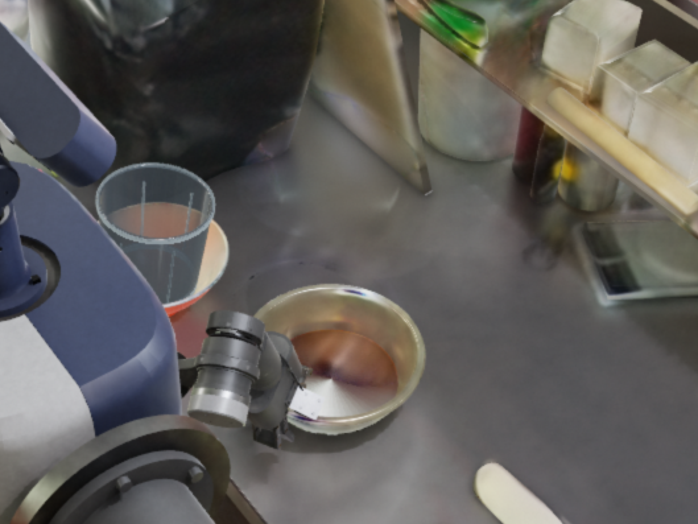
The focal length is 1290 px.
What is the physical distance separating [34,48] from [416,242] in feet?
2.093

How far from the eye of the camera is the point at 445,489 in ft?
5.185

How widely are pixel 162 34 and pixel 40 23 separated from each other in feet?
0.814

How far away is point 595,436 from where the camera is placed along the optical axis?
5.402 ft

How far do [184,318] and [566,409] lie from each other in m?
0.528

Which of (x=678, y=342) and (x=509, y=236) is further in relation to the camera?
(x=509, y=236)

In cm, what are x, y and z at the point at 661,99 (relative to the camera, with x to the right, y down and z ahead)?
(36.5, -18.9, 151.1)

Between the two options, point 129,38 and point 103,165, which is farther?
point 129,38

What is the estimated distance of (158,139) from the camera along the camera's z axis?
1.834m

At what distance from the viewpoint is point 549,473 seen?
1603 mm

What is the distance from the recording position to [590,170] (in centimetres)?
189.3

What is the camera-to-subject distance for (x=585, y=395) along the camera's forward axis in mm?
1694

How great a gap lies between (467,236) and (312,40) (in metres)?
0.366

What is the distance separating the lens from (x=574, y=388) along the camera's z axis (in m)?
1.702

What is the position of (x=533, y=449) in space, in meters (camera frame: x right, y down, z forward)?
(0.232, 0.236, 1.628)

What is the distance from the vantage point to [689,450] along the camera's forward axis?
1.635 metres

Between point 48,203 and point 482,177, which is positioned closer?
point 48,203

